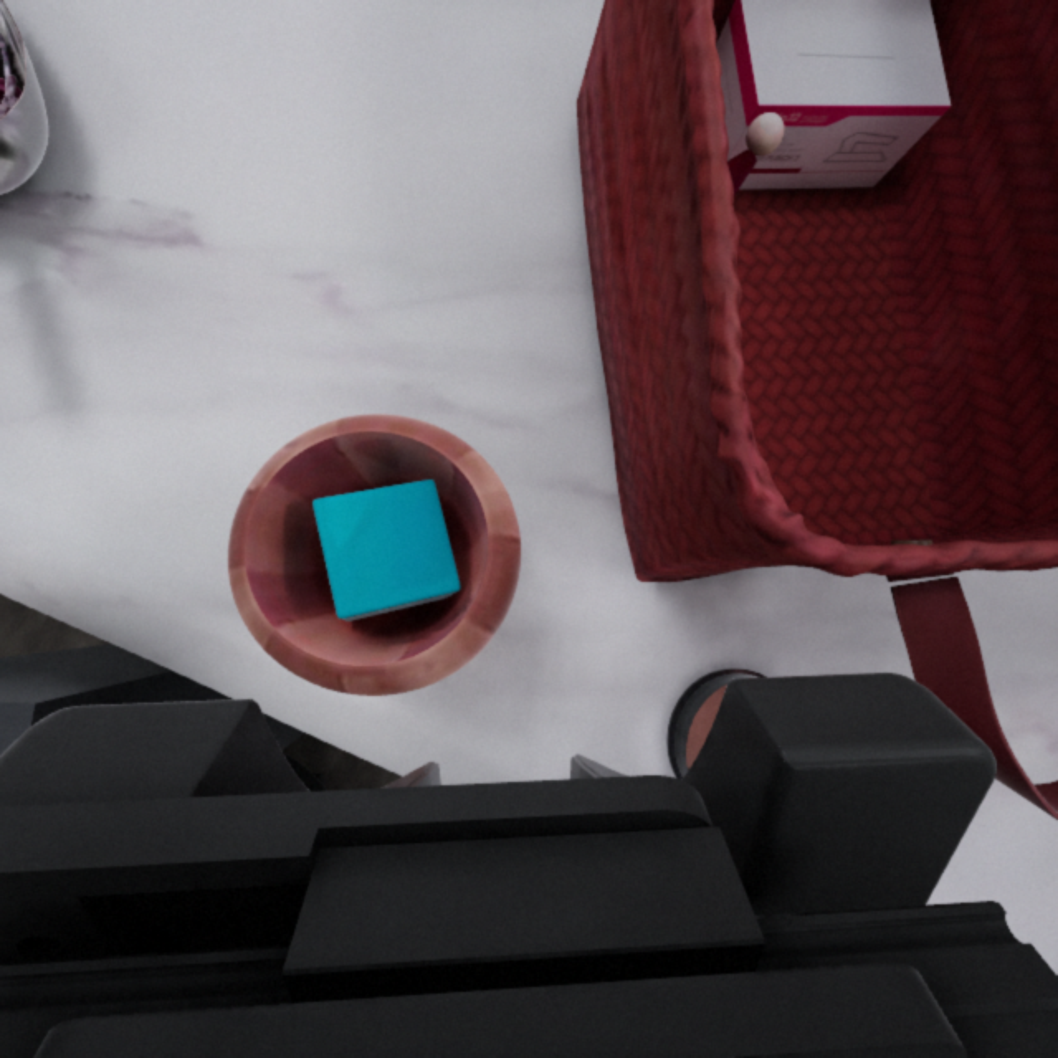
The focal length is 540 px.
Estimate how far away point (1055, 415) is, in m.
0.293
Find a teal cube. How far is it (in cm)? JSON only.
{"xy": [369, 539], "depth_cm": 17.0}
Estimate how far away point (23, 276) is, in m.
0.317
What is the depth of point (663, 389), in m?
0.244
